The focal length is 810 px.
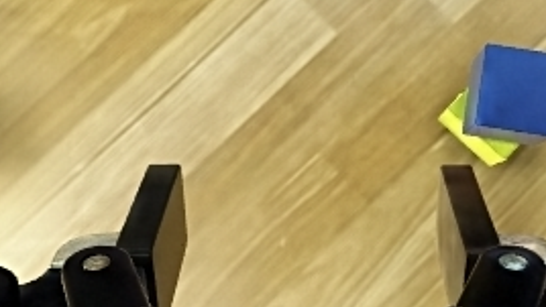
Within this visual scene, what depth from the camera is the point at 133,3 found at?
302 mm

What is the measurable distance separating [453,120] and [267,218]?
0.074m

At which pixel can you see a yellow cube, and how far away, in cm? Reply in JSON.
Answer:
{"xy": [453, 114], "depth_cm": 26.5}

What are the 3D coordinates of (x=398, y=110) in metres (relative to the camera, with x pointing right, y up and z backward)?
(0.045, 0.015, -0.291)

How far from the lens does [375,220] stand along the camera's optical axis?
28.8cm

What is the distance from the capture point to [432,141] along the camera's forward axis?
0.289m

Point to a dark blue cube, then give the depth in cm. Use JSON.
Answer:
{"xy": [524, 106], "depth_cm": 23.7}

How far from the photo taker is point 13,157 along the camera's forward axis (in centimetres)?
29.9

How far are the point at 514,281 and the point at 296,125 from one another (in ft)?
0.549

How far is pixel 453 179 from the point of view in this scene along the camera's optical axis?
17.2cm

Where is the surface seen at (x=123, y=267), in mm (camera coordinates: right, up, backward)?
(-25, -19, -139)

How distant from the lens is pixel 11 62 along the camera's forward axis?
0.303 meters

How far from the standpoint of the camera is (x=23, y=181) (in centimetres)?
29.8

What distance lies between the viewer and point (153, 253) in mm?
154

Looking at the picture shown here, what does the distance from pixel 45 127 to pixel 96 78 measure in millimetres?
25
